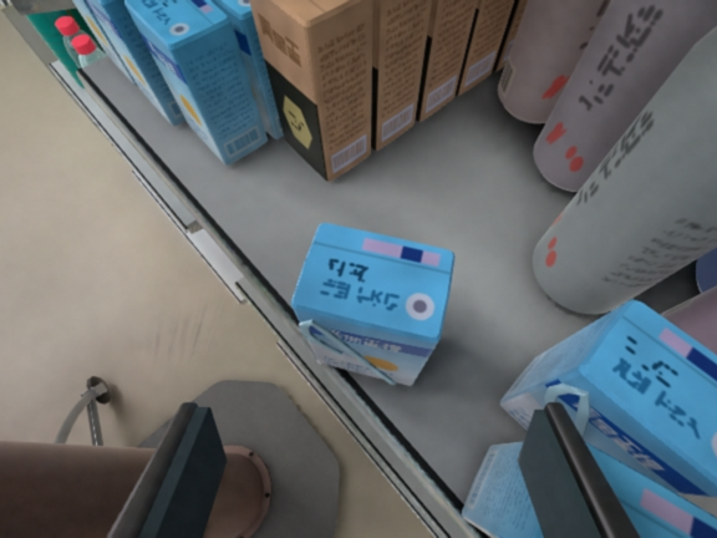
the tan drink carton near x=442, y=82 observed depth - 26.3 centimeters
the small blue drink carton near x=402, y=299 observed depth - 13.1 centimeters
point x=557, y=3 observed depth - 20.8 centimeters
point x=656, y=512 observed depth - 10.4 centimeters
